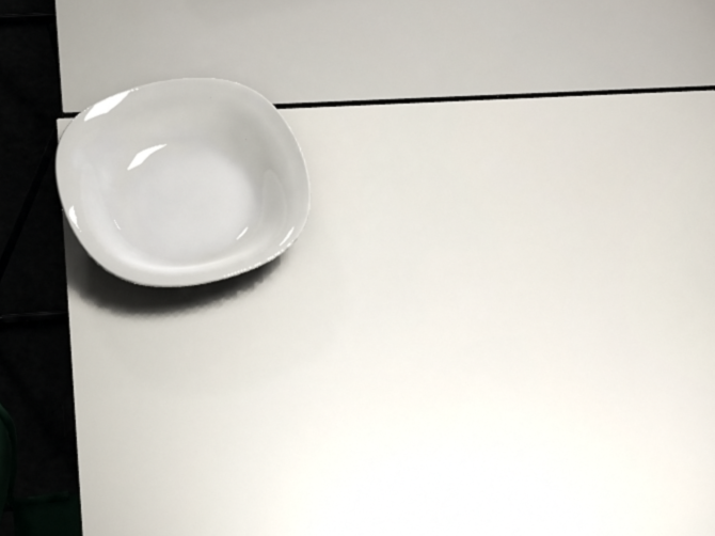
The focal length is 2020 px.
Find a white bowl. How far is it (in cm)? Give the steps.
Position in the image: (207, 211)
Edges: (64, 211), (301, 152)
Apparent size = √((301 - 64)² + (211 - 152)²) = 244 px
Physical size ≈ 21.2 cm
Distance from the camera = focal length × physical size / apparent size = 2020 × 21.2 / 244 = 175.5 cm
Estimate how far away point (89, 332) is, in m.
1.678
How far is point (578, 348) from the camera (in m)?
1.710
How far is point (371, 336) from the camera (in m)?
1.700
